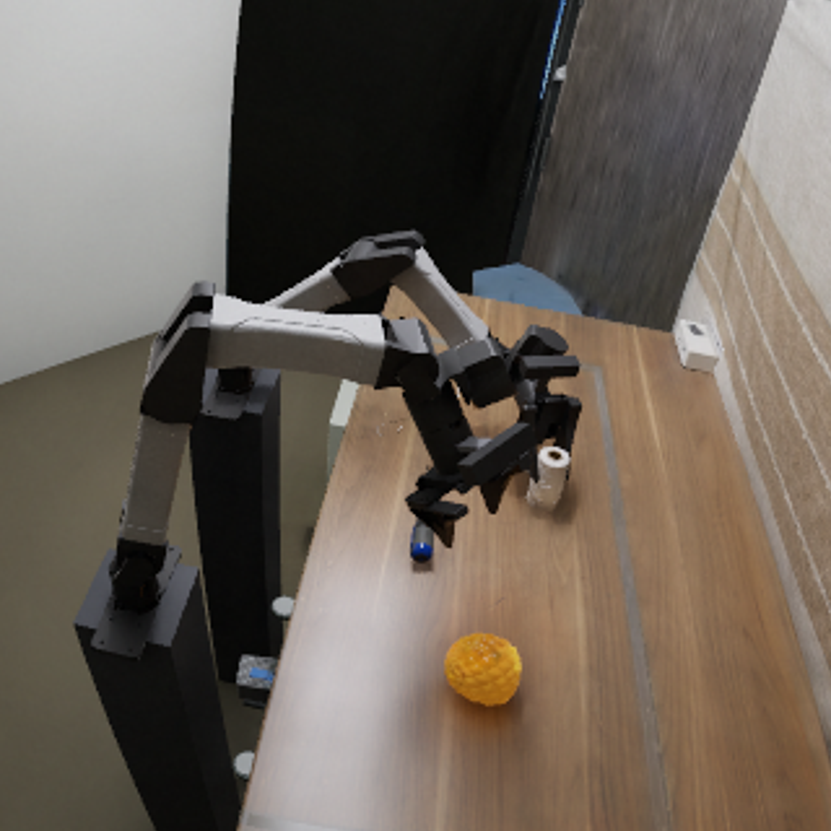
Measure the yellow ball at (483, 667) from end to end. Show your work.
Actual size ≈ 9.2 cm
Opposite edges: (447, 655), (519, 679)
Size in the image = √((519 − 447)² + (679 − 655)²) = 76 px
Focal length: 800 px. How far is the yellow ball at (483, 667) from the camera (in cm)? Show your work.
Depth = focal length × actual size / size in the image = 800 × 9.2 / 76 = 96.8 cm
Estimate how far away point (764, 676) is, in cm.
105.9
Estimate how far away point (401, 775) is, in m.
0.834
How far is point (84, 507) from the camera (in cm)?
210.0
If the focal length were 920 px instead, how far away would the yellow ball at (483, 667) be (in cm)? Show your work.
Depth = focal length × actual size / size in the image = 920 × 9.2 / 76 = 111.4 cm
